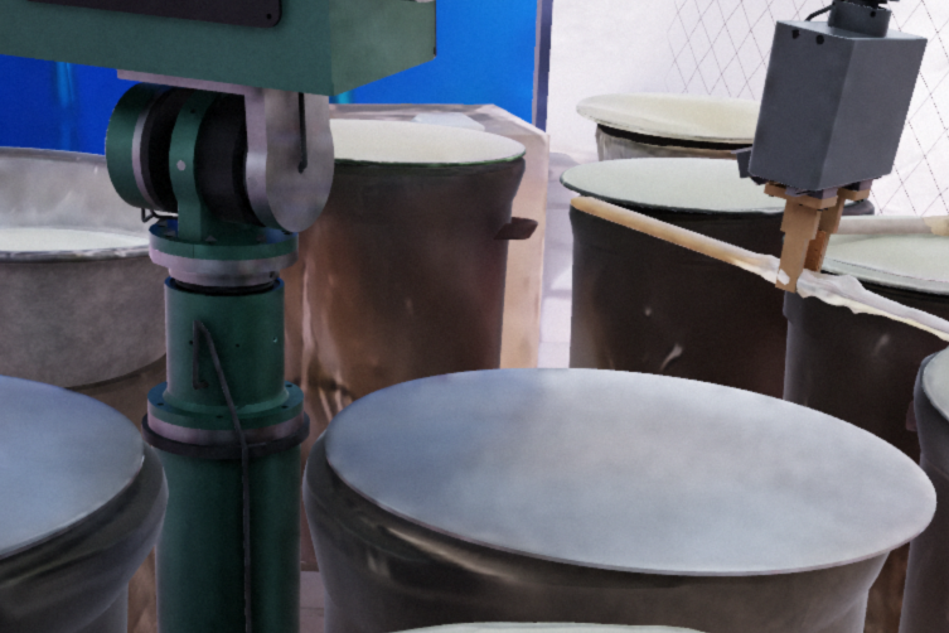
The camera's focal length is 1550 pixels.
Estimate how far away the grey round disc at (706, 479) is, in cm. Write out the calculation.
Real span ≈ 39.0 cm
Opposite edges: (323, 437), (936, 505)
Span in pixels = √((936 - 323)² + (505 - 437)²) = 617 px
Depth = focal length × real span / span in pixels = 1550 × 39.0 / 617 = 98.0 cm
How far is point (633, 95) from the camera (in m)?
2.618
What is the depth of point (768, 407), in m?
1.139
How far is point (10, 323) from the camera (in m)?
1.859
